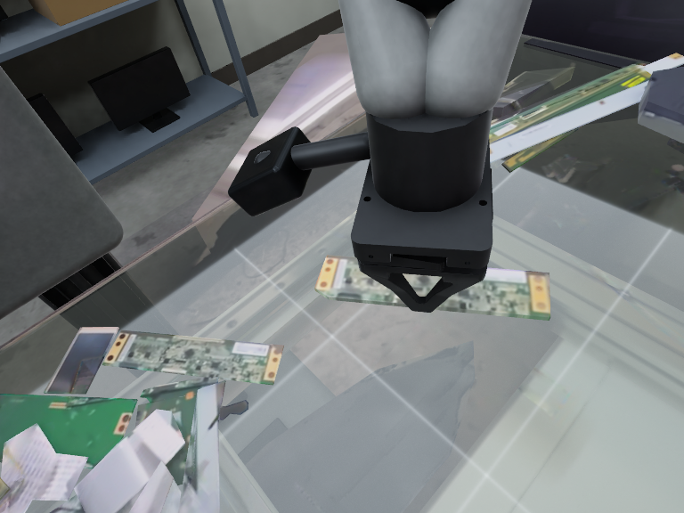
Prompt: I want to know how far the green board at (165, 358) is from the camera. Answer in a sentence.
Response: The depth is 13.7 inches.

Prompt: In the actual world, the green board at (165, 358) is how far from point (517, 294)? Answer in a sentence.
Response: I get 11.3 inches.

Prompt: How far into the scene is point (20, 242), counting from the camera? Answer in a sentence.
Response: The camera is 14.9 inches from point (20, 242).

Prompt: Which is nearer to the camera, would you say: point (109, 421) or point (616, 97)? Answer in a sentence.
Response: Point (109, 421) is in front.

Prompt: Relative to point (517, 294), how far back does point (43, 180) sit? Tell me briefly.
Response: By about 3.6 inches.

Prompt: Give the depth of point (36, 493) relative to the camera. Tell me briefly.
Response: Roughly 11.3 inches.

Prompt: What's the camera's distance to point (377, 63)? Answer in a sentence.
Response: It's roughly 6.4 inches from the lens.

